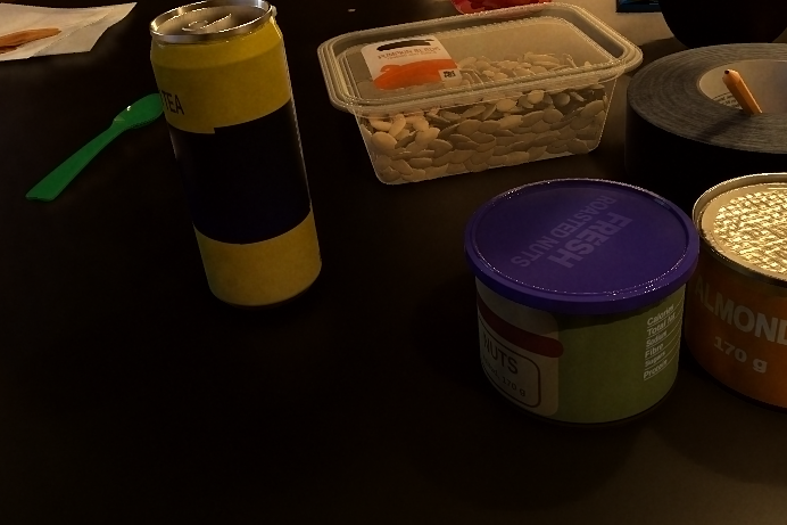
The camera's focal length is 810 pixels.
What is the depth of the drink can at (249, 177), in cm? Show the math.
True size ≈ 14.9 cm
Edges: (204, 1), (282, 304)
Size in pixels = √((282 − 204)² + (304 − 1)²) = 313 px
Distance = focal length × true size ÷ size in pixels = 810 × 14.9 ÷ 313 = 38.6 cm
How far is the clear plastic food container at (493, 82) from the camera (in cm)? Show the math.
True size ≈ 17.2 cm
Edges: (347, 112), (641, 63)
Size in pixels = √((641 − 347)² + (112 − 63)²) = 298 px
Distance = focal length × true size ÷ size in pixels = 810 × 17.2 ÷ 298 = 46.8 cm
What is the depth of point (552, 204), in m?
0.34
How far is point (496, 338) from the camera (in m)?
0.32
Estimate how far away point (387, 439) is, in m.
0.33
